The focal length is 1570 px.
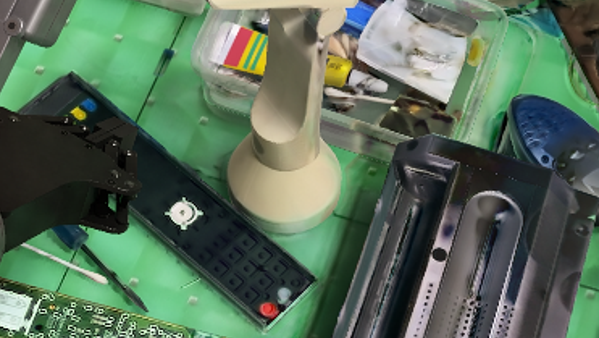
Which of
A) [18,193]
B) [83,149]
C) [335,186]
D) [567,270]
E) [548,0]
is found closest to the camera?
[18,193]

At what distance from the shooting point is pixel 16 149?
74.8 centimetres

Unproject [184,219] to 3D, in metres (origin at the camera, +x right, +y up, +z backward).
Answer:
(-0.067, -0.029, -0.917)

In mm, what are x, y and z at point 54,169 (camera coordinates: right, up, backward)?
(-115, 0, -744)

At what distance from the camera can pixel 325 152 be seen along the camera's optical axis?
90.7cm

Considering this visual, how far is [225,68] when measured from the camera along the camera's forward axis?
981 mm

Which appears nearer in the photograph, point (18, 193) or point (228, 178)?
point (18, 193)

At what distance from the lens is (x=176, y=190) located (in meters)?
0.93

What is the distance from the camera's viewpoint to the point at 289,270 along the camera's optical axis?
35.54 inches

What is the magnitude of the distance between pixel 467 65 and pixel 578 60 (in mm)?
71

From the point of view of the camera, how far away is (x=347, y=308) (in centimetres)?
84.8

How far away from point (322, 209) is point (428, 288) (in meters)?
0.11

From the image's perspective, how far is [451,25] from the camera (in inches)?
38.65

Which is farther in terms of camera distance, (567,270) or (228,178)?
(228,178)

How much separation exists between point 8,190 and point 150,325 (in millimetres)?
190

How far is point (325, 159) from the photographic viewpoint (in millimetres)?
905

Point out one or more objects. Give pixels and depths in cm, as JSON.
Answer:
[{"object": "beige desk lamp", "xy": [284, 144], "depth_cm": 86.6}, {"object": "radio", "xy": [473, 285], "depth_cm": 84.0}, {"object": "white plastic packet", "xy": [394, 54], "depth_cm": 96.0}]

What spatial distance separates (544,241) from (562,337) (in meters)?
0.06
